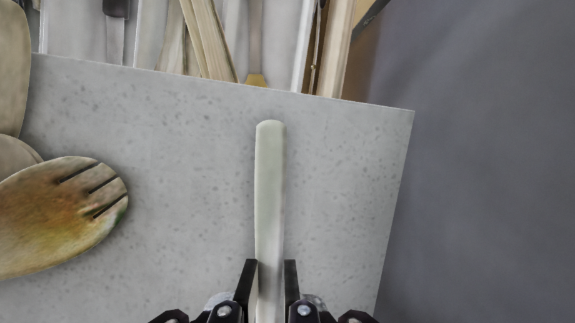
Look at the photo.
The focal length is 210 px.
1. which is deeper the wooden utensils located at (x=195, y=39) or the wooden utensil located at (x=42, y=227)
the wooden utensils
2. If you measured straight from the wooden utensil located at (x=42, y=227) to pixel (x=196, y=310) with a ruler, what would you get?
11.0 cm
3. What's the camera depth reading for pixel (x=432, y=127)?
12.6 cm
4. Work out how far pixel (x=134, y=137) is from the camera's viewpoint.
13.1 cm
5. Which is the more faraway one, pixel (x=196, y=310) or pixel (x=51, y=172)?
pixel (x=196, y=310)
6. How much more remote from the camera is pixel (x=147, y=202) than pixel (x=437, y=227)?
2.3 cm
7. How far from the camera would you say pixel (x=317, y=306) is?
9.2 cm
